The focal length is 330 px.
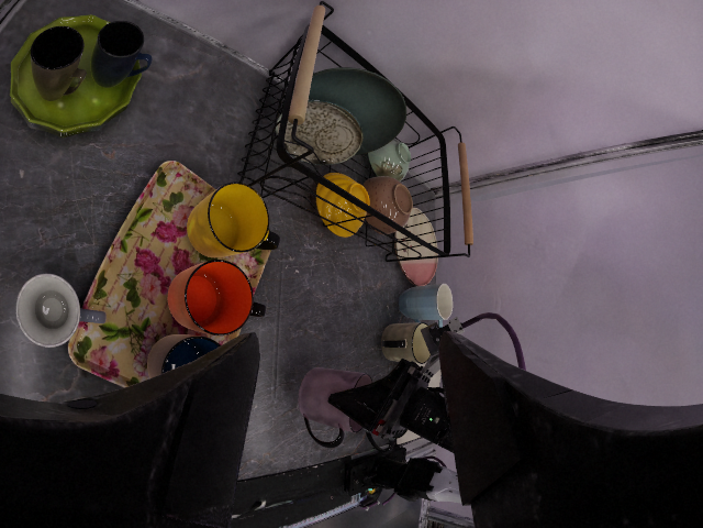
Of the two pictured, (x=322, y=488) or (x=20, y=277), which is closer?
(x=20, y=277)

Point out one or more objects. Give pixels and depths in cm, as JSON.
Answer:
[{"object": "orange red mug", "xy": [215, 311], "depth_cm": 43.3}, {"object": "light grey mug", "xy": [44, 320], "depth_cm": 26.0}, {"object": "dark blue cup", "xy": [109, 66], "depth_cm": 27.8}, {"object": "yellow mug", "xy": [243, 230], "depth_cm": 46.2}, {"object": "pinkish purple mug", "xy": [335, 381], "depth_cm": 44.4}, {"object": "brown grey cup", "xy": [57, 42], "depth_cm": 22.0}]

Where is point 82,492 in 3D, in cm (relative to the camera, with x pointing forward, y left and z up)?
(2.9, 3.9, -3.3)

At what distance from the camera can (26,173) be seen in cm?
25.4

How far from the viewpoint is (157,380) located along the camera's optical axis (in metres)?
0.065

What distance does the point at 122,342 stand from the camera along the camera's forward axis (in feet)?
1.098

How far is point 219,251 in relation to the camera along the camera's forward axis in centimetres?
39.3

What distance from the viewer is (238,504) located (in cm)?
40.9

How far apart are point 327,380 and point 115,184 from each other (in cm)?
39.3

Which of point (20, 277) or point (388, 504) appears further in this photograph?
point (388, 504)

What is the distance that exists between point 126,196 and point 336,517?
0.685 m

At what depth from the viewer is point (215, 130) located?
0.468m

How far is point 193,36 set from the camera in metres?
0.434

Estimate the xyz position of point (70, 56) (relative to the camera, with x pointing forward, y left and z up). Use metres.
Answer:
(0.247, 0.343, 0.253)

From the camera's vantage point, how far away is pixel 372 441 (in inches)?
24.09

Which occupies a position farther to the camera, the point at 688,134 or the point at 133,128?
the point at 688,134

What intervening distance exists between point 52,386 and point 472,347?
1.423 ft

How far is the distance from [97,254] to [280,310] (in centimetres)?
29.7
